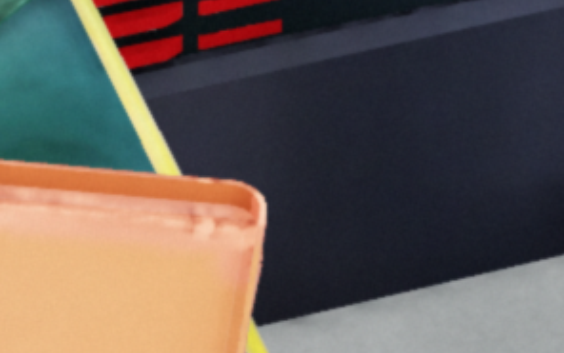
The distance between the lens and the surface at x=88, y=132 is 1.64 m.
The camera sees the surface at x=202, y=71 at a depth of 2.39 m.
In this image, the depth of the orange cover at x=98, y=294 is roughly 1.55 m.
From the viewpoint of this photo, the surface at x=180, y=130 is 2.41 m away.
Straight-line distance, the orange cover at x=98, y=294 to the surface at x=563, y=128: 0.97 m.
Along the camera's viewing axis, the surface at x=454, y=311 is 2.36 m out.
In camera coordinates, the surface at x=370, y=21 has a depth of 2.42 m.
